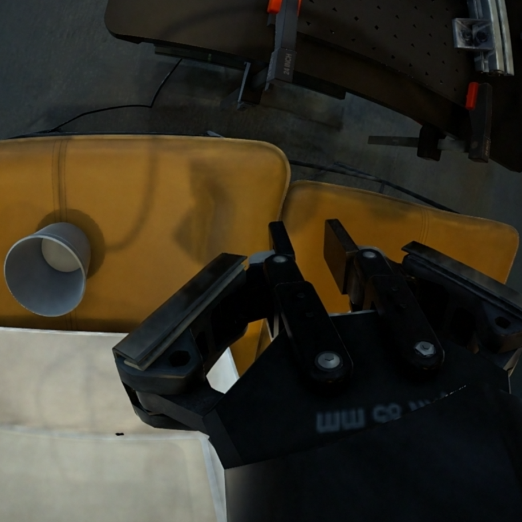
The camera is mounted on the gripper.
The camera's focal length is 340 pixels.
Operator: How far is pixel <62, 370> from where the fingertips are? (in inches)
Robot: 12.6
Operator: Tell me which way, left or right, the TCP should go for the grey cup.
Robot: left
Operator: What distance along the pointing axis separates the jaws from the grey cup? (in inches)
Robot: 4.5
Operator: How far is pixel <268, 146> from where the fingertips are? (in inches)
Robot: 6.7
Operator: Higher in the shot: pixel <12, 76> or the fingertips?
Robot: pixel <12, 76>
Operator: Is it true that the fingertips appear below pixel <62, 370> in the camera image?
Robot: no
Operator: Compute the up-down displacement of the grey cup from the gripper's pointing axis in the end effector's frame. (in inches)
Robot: 3.5 down
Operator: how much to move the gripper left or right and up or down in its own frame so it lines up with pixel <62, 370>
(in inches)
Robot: 9.1 left / 8.1 down
